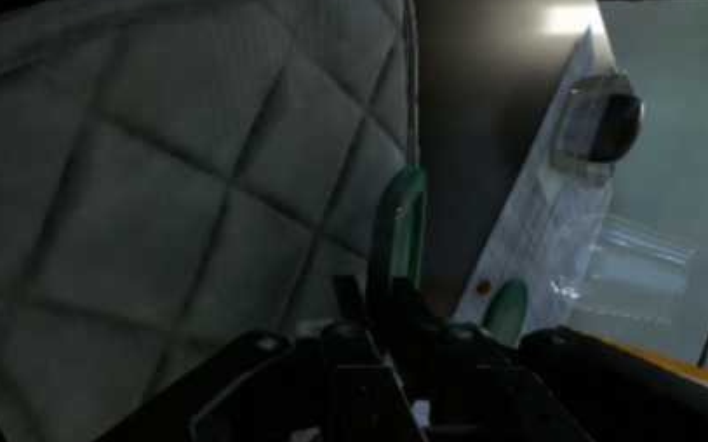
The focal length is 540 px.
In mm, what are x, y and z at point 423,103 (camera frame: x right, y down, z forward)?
(35, -61, 293)

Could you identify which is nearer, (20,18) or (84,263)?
(20,18)

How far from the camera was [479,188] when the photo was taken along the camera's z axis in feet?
1.236

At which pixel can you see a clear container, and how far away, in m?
(583, 133), 0.437 m

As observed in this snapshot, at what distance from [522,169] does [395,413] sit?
36.6 cm

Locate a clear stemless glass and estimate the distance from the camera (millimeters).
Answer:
(578, 261), 486 millimeters

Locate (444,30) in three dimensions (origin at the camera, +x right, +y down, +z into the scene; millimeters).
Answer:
(45, -98, 293)

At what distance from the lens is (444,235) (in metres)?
0.352

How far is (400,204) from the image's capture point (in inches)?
6.43

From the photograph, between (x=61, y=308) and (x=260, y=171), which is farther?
(x=260, y=171)

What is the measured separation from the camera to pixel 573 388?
0.131 metres

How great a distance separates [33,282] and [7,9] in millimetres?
68

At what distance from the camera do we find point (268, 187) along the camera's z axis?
188 millimetres

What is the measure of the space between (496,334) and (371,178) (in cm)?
27.1

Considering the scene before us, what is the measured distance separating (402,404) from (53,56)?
109 mm

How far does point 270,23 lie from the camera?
0.575ft

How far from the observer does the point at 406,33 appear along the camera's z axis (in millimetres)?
238

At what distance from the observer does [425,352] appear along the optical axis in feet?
0.448

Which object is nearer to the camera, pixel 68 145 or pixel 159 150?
pixel 68 145
